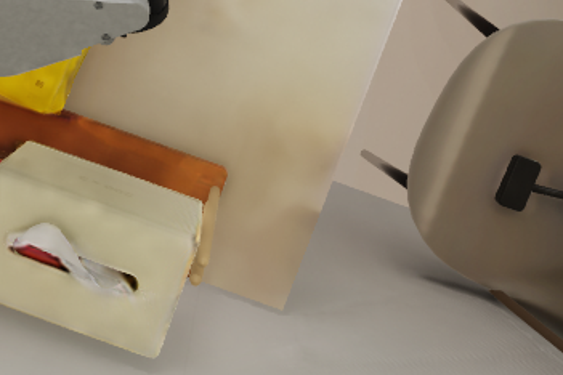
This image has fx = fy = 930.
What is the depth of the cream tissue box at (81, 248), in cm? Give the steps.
Physical size: about 15.5 cm
Endpoints: (54, 323), (110, 168)
Apparent size = sqrt((110 - 54)^2 + (323 - 168)^2) = 165 px
Distance = focal length * physical size / apparent size = 930 * 15.5 / 165 = 87.4 cm
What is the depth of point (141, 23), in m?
0.688
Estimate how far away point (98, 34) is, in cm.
69.2
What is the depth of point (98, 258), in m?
0.833
